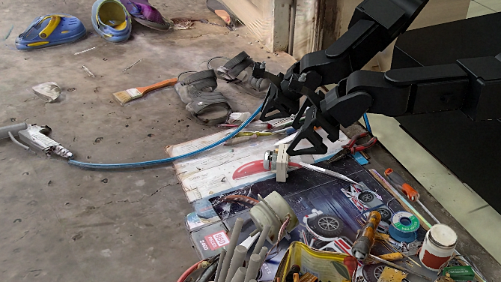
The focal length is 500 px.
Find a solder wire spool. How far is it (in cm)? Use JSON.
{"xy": [399, 227], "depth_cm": 92.0}
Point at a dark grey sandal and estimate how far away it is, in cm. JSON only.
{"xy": [216, 112], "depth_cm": 125.6}
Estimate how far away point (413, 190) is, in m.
1.022
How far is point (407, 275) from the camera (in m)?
0.872
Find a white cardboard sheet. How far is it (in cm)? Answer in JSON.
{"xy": [231, 163], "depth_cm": 111.9}
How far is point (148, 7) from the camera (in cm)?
163.5
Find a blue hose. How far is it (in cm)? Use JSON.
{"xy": [257, 111], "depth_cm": 122.6}
